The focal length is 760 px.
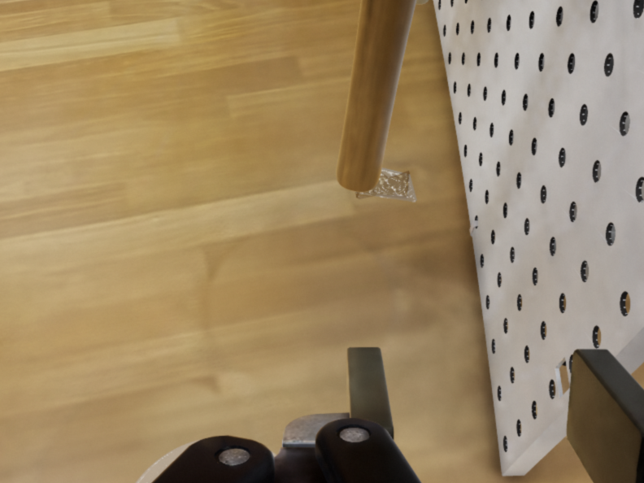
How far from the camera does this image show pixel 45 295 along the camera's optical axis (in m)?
0.419

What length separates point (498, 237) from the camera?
38.3cm

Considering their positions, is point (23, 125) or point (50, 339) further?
point (23, 125)

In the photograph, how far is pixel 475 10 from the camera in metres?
0.431

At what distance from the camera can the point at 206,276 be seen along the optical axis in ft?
1.400

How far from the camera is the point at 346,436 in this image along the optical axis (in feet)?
0.381

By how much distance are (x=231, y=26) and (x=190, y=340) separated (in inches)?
9.34

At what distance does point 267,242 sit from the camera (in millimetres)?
439

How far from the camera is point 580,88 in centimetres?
27.6

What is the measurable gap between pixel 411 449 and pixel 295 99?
23.7 cm

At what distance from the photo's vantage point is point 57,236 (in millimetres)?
439

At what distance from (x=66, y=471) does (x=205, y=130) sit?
22.0 cm

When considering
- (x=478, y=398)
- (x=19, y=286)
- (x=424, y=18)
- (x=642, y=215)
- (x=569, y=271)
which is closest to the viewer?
(x=642, y=215)

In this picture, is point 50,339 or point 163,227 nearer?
point 50,339

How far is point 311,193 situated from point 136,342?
5.32 inches

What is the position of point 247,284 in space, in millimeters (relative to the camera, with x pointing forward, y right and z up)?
(425, -42, -24)

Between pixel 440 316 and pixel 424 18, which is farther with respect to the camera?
pixel 424 18

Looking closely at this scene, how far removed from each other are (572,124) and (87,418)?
27.1 cm

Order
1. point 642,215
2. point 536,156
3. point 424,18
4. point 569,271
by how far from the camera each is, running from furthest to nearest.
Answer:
1. point 424,18
2. point 536,156
3. point 569,271
4. point 642,215

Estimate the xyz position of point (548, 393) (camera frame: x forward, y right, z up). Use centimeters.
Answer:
(30.3, 9.1, -6.1)

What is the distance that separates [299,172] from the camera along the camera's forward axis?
0.464m

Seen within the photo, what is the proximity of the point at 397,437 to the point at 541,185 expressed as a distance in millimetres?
148

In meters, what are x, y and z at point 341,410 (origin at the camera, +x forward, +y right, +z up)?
(0.388, 0.010, -0.086)
